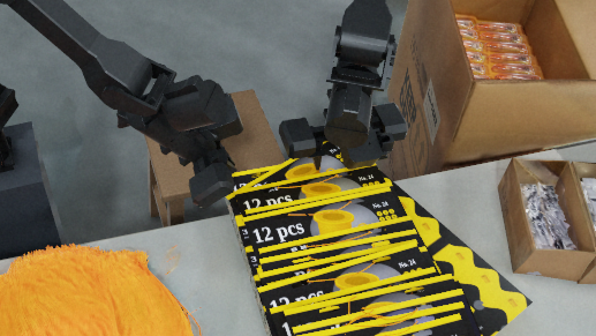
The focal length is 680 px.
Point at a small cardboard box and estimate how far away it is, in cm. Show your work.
Pixel: (556, 176)
Endpoints: (546, 160), (546, 276)
Size in pixels = 276 - 160 = 116 px
Physical size ≈ 18.1 cm
Depth = focal length · physical size / size in pixels = 680 · 18.1 / 116 = 106.1 cm
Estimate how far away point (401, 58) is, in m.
1.648
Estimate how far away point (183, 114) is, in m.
0.860
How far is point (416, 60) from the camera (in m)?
1.495
